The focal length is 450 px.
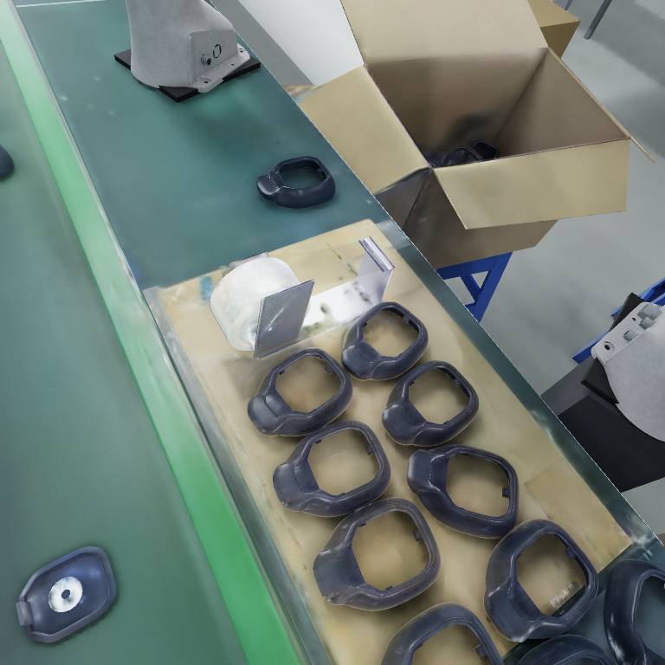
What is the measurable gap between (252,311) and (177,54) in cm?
57.1

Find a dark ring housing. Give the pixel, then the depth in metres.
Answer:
(362, 368), 0.524 metres

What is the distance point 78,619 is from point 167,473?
0.137 m

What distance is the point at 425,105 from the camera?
41.15 inches

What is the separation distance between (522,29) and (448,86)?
0.201 metres

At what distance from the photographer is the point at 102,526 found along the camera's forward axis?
17.01 inches

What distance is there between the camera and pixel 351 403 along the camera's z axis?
0.524m

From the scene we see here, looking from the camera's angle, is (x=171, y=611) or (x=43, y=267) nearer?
(x=171, y=611)

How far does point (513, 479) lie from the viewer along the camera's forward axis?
0.469m

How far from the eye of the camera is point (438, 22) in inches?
37.80

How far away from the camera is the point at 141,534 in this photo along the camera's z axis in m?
0.433

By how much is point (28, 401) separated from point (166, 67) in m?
0.601

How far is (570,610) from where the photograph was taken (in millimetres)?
412

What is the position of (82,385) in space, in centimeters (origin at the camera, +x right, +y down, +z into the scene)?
(-27.9, 5.9, 50.3)

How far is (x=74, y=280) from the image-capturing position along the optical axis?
1.887 feet

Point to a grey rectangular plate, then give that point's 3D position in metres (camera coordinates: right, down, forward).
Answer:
(282, 317), at (-0.053, -0.016, 0.482)

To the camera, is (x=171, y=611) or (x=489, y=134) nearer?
(x=171, y=611)

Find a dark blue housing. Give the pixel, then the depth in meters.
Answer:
[616,629], 0.421 meters

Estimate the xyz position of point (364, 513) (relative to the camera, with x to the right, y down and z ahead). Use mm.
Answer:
(30, 174, 433)

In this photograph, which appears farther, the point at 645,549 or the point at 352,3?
the point at 352,3
